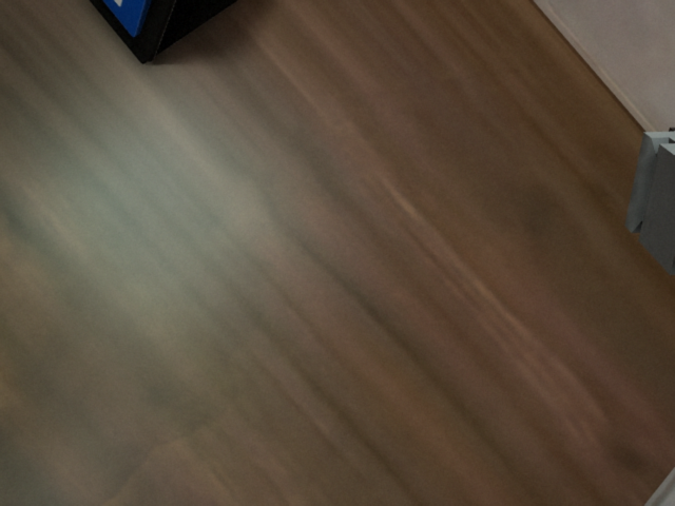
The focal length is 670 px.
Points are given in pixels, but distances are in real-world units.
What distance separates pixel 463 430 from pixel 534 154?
165 mm

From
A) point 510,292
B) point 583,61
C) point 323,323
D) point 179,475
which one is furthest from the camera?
point 583,61

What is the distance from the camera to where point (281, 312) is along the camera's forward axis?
1.156ft

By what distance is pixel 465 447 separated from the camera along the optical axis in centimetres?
36.4

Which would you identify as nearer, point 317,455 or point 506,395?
point 317,455

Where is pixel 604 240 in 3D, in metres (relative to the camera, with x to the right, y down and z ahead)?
(0.159, -0.007, 0.400)

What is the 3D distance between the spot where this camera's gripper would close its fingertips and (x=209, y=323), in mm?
274

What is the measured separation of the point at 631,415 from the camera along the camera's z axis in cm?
38.8

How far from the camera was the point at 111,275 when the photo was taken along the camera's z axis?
33.6 centimetres

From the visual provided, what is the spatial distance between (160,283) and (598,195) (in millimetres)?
259

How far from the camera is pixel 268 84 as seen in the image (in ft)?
1.21

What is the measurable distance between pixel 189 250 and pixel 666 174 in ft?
0.97

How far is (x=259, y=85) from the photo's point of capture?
1.203 feet

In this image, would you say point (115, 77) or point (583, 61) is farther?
point (583, 61)

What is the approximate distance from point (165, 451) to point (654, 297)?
0.959ft

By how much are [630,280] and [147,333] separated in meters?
0.28

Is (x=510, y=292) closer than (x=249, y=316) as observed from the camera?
No

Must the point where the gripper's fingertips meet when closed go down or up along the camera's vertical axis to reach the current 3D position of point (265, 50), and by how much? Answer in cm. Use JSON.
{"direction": "up", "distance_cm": 10.4}

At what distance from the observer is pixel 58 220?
334 millimetres

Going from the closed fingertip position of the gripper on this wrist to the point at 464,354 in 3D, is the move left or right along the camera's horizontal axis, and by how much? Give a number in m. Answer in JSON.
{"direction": "right", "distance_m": 0.073}

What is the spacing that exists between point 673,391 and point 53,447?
0.34 metres

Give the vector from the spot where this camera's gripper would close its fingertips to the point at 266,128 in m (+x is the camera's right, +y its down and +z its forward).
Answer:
(-0.036, -0.060, 0.284)

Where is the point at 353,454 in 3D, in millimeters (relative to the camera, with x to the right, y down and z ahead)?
(9, 105, 350)

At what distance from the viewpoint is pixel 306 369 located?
13.82 inches

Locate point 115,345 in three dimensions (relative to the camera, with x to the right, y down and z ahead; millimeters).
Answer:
(-110, 46, 332)

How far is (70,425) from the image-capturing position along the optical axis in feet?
1.06

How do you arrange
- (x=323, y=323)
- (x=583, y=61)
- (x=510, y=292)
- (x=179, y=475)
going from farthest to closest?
(x=583, y=61) > (x=510, y=292) > (x=323, y=323) > (x=179, y=475)
